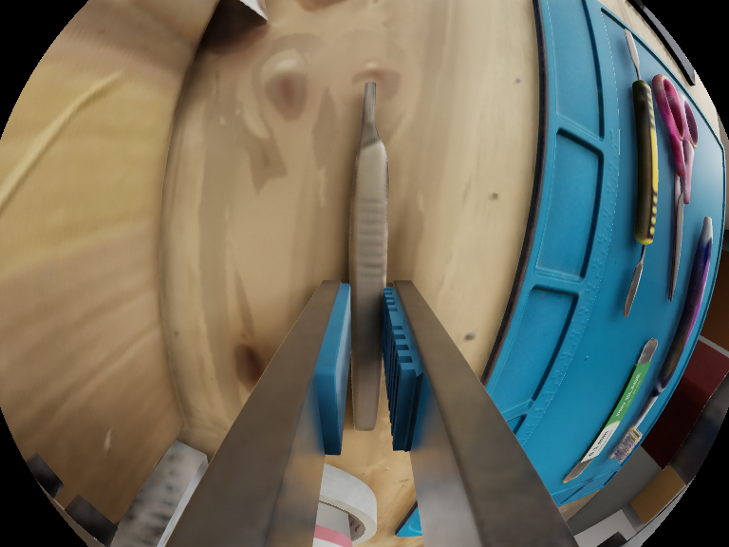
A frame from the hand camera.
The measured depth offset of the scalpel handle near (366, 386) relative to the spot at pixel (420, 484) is 6 centimetres.
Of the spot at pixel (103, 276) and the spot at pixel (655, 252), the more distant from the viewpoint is the spot at pixel (655, 252).
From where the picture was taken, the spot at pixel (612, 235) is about 8 centimetres away.
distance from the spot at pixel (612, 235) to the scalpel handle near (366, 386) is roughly 12 centimetres
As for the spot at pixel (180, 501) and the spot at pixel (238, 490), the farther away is the spot at pixel (180, 501).
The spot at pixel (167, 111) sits 6 centimetres from the camera.
